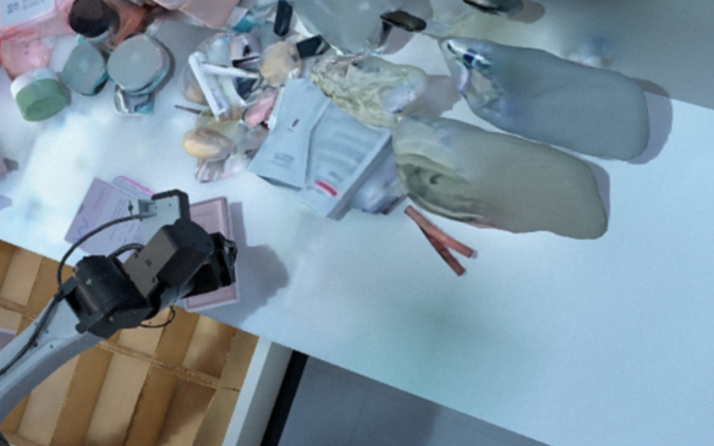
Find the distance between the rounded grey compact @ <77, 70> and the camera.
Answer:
2.25 m
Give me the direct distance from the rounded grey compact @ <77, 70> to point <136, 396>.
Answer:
0.47 m
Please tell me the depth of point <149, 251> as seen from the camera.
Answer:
1.87 m
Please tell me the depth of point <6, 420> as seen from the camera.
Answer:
2.36 m
